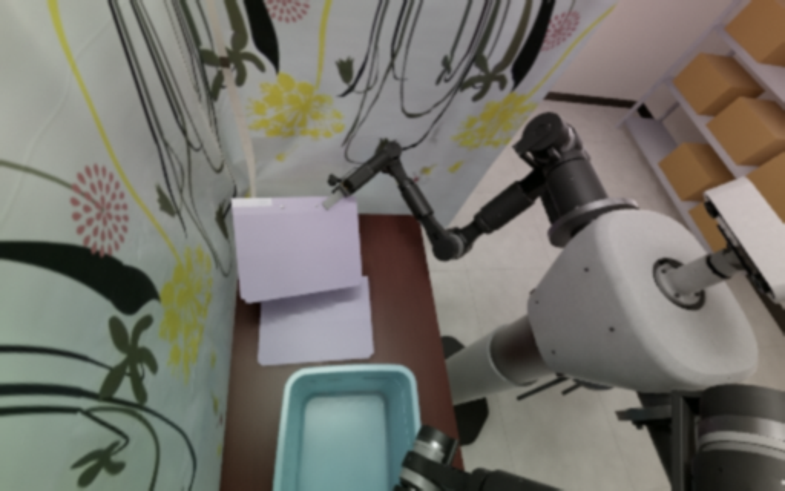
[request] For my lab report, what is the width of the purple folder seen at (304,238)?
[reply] 319 mm
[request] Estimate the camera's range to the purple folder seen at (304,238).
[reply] 896 mm
